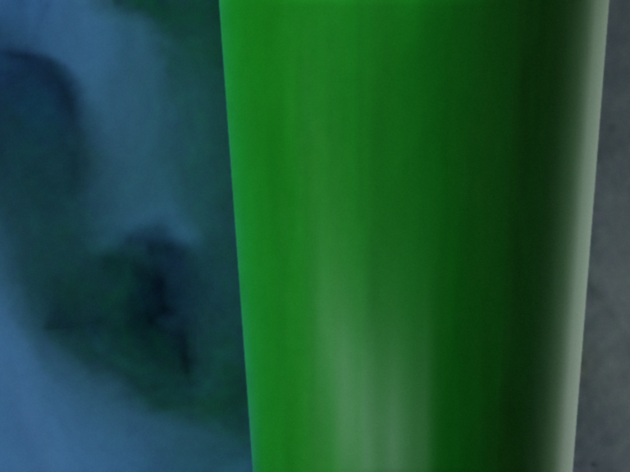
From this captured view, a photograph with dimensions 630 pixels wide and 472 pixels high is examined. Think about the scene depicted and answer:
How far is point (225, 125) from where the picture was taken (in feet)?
0.37

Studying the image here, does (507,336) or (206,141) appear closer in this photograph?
(507,336)

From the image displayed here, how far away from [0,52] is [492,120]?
0.11 meters

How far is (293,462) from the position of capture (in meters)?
0.04

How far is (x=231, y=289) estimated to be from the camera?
0.11 metres

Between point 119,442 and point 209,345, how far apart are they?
0.01 metres

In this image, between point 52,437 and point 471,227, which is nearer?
point 471,227

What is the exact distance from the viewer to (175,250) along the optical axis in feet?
0.36

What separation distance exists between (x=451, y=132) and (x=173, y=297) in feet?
0.27

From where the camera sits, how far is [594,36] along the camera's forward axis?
3.7cm

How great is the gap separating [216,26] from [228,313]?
0.04 m

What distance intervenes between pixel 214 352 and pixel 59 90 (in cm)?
4.3

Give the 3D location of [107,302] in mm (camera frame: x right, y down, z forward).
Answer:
(-25, 8, 109)

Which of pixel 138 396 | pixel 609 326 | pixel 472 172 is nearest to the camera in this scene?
pixel 472 172

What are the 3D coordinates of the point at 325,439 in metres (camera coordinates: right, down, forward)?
(0.000, 0.009, 0.041)

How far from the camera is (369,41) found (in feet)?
0.11

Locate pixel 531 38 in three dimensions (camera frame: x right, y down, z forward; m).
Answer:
(0.008, -0.008, 0.034)

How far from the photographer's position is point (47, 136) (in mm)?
115

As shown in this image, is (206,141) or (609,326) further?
(609,326)

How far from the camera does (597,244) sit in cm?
19.0

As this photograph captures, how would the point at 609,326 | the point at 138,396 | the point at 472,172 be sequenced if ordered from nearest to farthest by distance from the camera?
the point at 472,172 < the point at 138,396 < the point at 609,326

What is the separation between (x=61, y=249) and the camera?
0.357 feet
